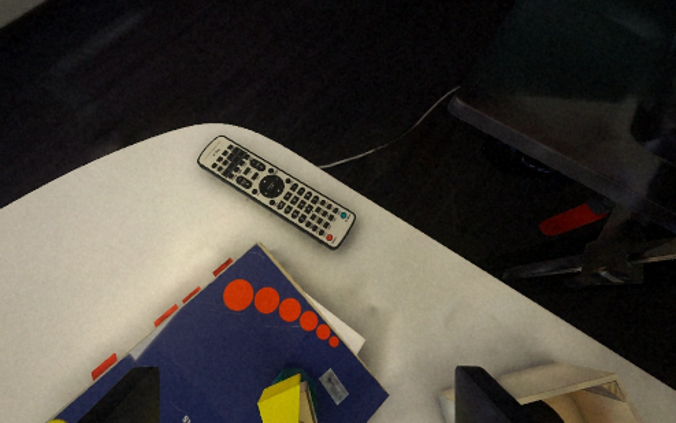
Compute the depth of the spot at pixel 112,199 in camera coordinates.
=> approx. 332 millimetres
Compute the depth of the yellow block near 281,420 in camera coordinates.
=> approx. 165 millimetres
Compute the depth of the spot at pixel 236,238 in camera coordinates.
=> approx. 335 millimetres
Compute the depth of the white triangle near 341,326 in camera coordinates.
=> approx. 280 millimetres
